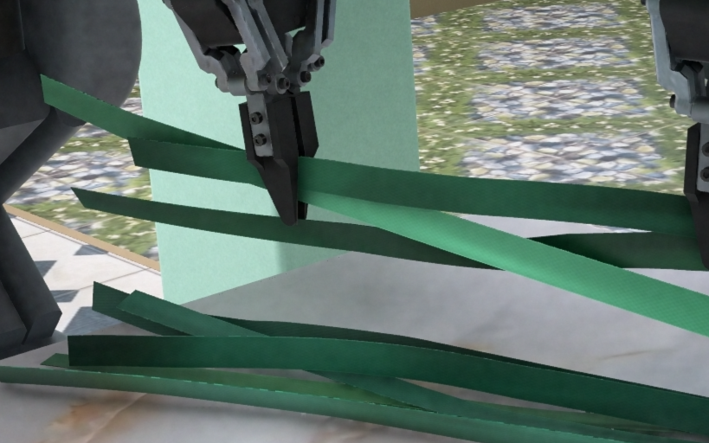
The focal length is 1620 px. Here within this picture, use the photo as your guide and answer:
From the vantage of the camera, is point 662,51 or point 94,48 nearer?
point 662,51

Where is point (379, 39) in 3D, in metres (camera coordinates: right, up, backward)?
(0.028, 0.202, -1.794)

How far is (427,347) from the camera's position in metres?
0.766

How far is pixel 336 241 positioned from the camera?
0.745 meters

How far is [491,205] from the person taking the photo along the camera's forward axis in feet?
2.265

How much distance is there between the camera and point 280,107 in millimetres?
723

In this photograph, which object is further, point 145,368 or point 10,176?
point 10,176

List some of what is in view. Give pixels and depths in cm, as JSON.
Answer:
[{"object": "dark green strip", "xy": [503, 199], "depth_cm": 68.7}, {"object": "long green strip", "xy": [593, 276], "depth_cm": 67.5}]

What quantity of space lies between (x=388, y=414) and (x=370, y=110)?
1.106 meters

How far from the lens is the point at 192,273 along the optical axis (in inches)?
73.81

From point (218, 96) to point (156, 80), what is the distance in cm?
10.2

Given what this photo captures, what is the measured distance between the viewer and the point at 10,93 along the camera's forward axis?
1054 millimetres

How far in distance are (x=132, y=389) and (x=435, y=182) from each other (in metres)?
0.189

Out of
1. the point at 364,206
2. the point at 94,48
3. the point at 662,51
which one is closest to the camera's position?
the point at 662,51

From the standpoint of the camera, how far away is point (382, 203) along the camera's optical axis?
0.721m

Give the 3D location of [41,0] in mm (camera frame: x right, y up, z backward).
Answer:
(-201, 143, -1044)

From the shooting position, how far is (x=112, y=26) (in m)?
1.036

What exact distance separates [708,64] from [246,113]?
0.210 meters
